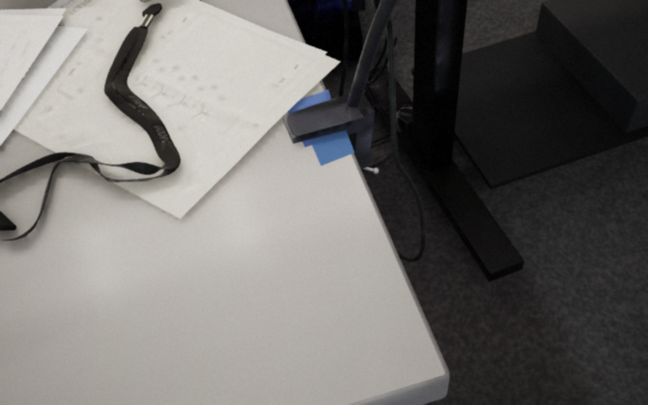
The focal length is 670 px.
> distance camera the black lanyard ribbon located at (169, 158)
In m, please. Just the number.
0.520
> Say which is more distant from the camera: the point at (247, 103) or the point at (101, 320).
point at (247, 103)
> What's the length of the vector from the point at (101, 320) to the black lanyard ribbon located at (169, 158) (m)? Just the number.
0.138
> Which has the larger distance to the camera, the point at (236, 71) or the point at (550, 395)?
point at (550, 395)
> Which is nearer to the camera, would you say: the point at (191, 88) or the point at (645, 66)?
point at (191, 88)
> Next, the distance between the point at (550, 395) and the point at (645, 66). In m, please. Just the number.
0.690
